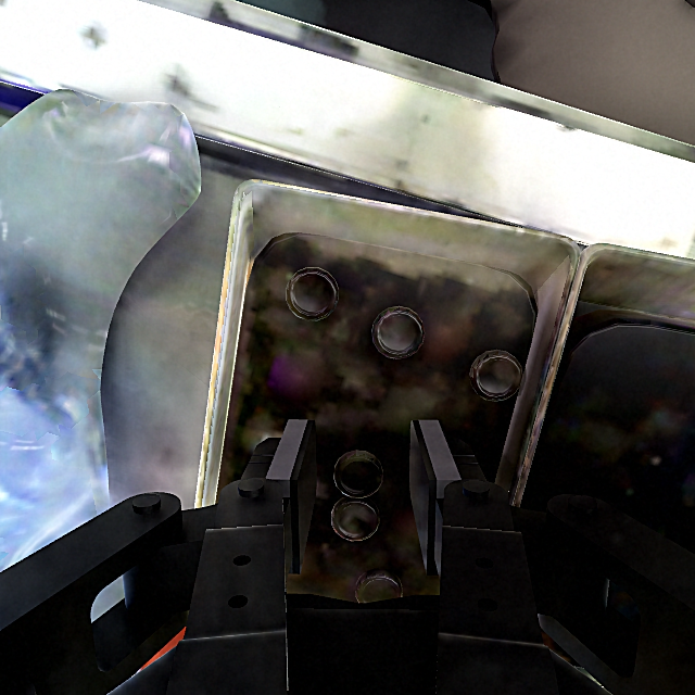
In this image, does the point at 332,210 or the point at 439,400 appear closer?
the point at 332,210

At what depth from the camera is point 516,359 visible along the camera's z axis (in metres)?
0.159

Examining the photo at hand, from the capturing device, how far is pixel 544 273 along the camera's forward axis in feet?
0.508

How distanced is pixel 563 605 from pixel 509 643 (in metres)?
0.048

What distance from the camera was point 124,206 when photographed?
0.221 meters

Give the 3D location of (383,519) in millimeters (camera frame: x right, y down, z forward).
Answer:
(11, 50, 175)

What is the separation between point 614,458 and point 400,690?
4.37 inches

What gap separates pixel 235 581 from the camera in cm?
8.1

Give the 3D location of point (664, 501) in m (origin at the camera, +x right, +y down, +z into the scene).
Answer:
(0.086, 0.042, 0.163)

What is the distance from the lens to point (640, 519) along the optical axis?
164mm

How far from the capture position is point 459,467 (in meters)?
0.136

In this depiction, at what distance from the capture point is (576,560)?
105 mm

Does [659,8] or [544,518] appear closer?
[544,518]

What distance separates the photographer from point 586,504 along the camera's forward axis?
0.351 feet

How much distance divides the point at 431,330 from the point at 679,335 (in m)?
0.062

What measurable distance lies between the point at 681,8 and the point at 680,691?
1.229 feet

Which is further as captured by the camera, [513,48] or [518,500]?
[513,48]
